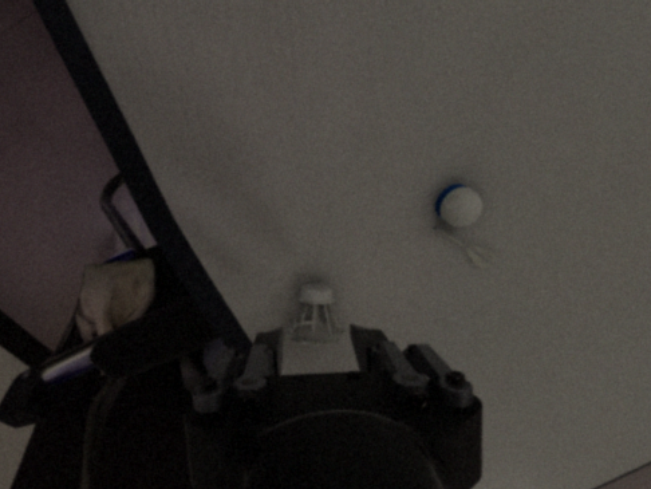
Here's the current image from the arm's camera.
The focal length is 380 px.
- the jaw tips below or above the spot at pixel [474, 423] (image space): above
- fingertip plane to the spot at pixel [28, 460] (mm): 86
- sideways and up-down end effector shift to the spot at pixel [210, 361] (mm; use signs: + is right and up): [-150, -159]
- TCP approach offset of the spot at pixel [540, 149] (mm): 52
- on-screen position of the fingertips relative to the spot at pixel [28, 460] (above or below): above
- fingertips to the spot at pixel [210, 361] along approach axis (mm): 338
